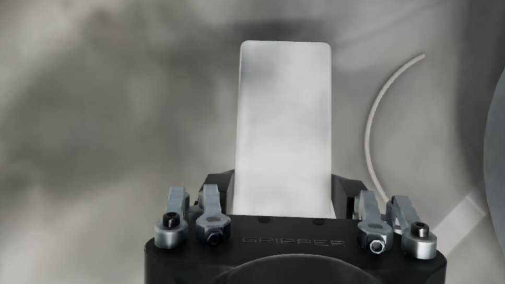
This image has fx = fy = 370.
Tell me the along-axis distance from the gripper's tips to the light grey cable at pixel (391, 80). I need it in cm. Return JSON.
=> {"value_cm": 17.4}
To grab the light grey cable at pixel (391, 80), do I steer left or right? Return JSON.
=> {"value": "right"}
